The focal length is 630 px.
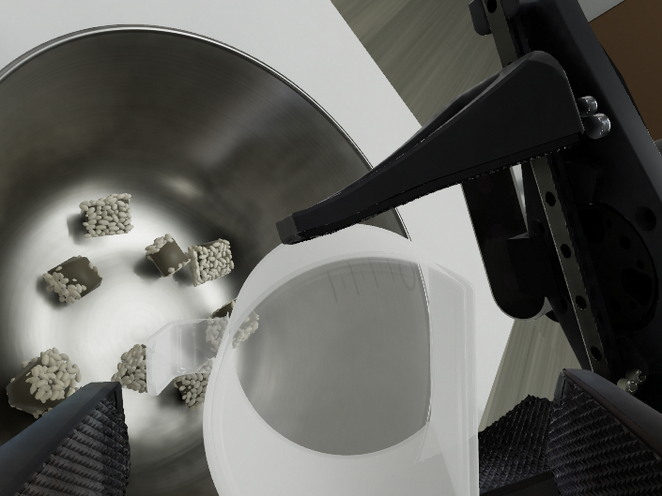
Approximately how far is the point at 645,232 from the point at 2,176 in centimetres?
22.9

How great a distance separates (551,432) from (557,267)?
3.20 inches

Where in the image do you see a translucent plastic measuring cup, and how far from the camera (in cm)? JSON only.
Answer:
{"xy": [386, 417], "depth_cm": 11.0}

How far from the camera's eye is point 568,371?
12.0cm

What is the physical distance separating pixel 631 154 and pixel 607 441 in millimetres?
80

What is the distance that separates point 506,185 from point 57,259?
19.7 cm

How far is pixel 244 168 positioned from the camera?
13.01 inches

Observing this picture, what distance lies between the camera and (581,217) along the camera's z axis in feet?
0.596

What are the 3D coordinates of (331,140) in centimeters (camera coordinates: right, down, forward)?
(0.0, -5.5, 31.6)

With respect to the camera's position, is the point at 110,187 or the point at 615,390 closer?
the point at 615,390

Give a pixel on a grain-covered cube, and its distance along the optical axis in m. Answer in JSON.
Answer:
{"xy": [208, 258], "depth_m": 0.319}

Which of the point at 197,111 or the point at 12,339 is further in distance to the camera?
the point at 197,111

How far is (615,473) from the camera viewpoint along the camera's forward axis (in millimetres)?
101

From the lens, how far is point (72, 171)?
0.940 ft

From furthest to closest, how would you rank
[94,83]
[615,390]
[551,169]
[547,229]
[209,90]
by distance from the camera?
[209,90] > [94,83] > [547,229] > [551,169] > [615,390]

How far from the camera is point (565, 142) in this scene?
0.479 ft

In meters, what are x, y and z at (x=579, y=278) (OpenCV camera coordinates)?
(0.068, 0.008, 0.172)

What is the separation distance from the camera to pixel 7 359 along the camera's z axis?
253 mm

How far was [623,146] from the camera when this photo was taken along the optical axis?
6.10 inches
